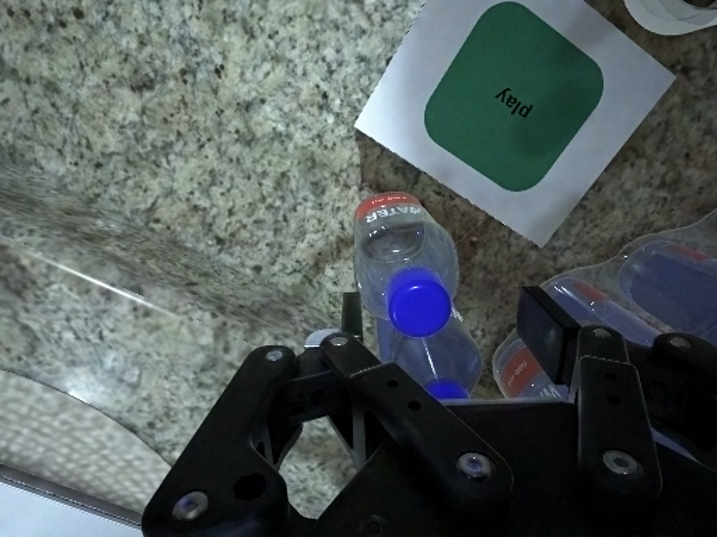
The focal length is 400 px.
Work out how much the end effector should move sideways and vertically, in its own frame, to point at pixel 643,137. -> Right by 207 mm, up by 58 mm
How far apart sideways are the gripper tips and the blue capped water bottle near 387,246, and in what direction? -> Left by 17 mm
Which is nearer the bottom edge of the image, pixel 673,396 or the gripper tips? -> Pixel 673,396
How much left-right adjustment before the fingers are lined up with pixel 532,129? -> Right by 85 mm
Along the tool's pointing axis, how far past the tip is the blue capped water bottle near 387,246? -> 57 mm
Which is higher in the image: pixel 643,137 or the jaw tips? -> Pixel 643,137
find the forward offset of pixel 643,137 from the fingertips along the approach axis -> 198 mm
